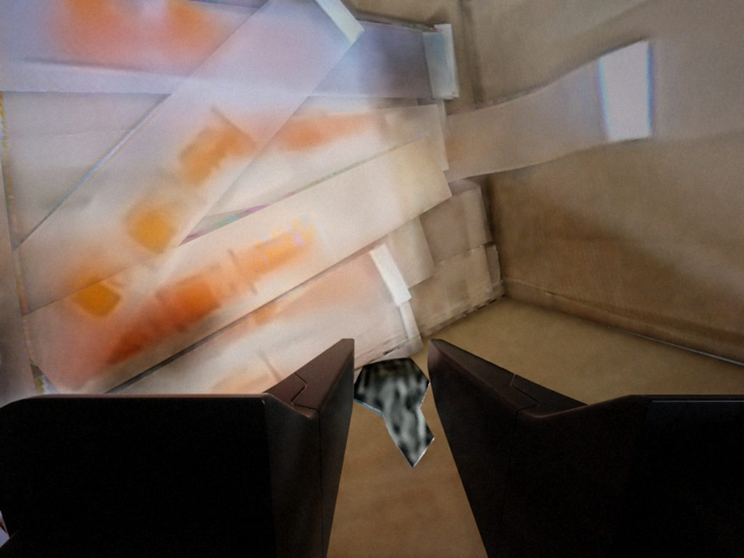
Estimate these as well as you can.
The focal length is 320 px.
Is the arm lined up on the plastic strip at pixel (102, 352), give or take 2 inches? Yes or no?
No
Camera distance of the plastic strip at pixel (102, 352)?
5.9 inches
Could you work out the full three-part move from my fingertips to the plastic sleeve at pixel (83, 229)?
Left: 5.2 inches, up: 1.4 inches and forward: 2.1 inches
